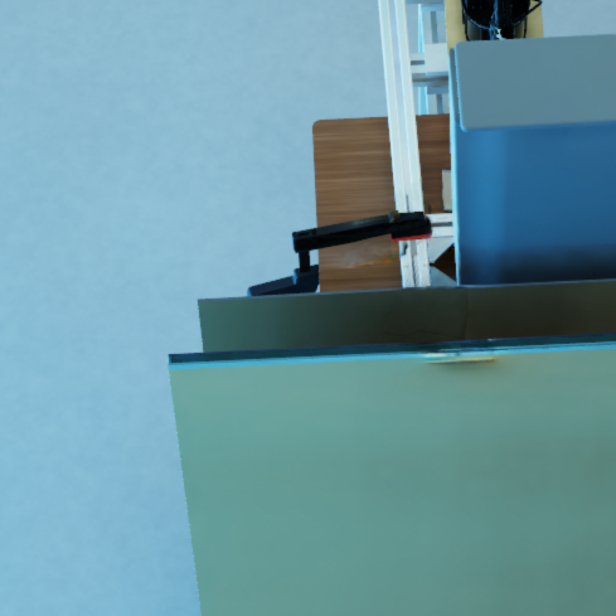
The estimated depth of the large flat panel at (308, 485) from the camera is 4.7 m.
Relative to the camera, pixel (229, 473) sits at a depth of 4.6 m.
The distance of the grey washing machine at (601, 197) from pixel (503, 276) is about 0.2 m.
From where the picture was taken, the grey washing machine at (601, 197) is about 4.4 m away.
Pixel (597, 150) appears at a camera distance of 4.3 m.
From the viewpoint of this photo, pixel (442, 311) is 4.5 m away.
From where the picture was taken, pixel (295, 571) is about 4.9 m away.
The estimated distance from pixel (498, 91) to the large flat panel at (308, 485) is 0.7 m.
